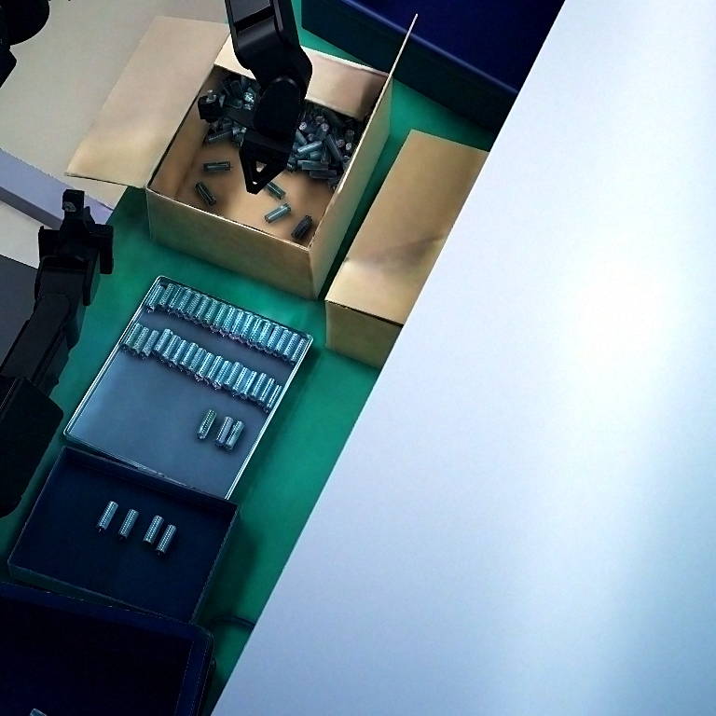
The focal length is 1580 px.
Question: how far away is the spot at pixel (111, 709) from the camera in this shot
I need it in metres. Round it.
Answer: 2.0 meters

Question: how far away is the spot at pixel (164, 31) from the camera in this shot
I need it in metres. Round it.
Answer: 2.4 meters

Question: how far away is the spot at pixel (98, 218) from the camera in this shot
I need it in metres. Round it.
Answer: 3.2 meters

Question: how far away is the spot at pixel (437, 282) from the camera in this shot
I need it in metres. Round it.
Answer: 1.5 meters

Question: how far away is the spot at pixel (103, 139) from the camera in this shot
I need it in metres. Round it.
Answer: 2.3 meters

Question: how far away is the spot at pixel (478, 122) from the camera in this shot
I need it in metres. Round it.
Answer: 2.5 meters

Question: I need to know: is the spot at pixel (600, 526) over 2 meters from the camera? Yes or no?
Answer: no

